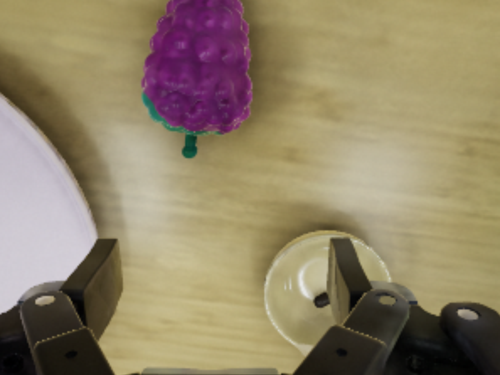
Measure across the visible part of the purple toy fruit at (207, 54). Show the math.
Actual size ≈ 4.5 cm
Edges: (148, 54), (250, 54)
Size in the image = 250 - 148 = 102 px
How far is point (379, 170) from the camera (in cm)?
23.5
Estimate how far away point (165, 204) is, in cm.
24.2
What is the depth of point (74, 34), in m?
0.215
